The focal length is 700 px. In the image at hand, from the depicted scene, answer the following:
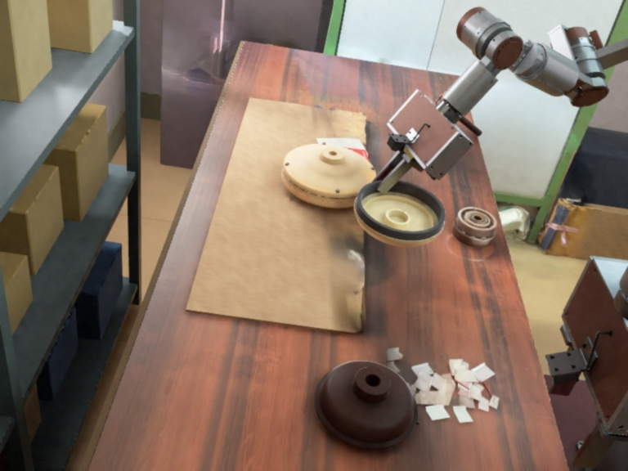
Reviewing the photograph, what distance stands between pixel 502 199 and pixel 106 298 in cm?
150.1

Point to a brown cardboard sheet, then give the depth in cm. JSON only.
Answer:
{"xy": [261, 224], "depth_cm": 124.4}

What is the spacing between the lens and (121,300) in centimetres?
203.7

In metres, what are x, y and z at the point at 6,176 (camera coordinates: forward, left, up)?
(1.090, 0.482, 0.093)

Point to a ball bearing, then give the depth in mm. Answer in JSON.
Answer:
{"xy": [476, 222], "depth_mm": 1295}

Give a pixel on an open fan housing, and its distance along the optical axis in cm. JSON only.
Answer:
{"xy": [418, 220], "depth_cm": 121.0}

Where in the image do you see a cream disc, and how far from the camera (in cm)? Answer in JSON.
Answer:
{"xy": [311, 171], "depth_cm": 130.4}

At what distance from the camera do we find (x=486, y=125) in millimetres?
2447

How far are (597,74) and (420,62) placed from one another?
3.333ft

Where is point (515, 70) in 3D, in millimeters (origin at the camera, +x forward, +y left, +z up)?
(1225, -355, 290)

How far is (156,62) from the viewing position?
292.8 cm

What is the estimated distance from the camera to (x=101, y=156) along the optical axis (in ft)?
5.733

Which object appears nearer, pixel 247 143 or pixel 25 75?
pixel 25 75

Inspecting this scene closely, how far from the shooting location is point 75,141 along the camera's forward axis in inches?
61.87

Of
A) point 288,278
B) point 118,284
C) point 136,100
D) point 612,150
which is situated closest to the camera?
point 288,278

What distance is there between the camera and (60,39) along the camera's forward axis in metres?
1.460

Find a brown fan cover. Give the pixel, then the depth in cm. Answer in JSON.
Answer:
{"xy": [354, 402], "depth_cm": 90.6}

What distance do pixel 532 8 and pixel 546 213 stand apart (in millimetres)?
810

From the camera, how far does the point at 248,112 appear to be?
157.3 cm

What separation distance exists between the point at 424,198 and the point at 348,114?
46.8cm

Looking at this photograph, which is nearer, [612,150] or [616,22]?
[616,22]

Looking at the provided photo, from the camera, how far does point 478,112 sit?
2.417 meters
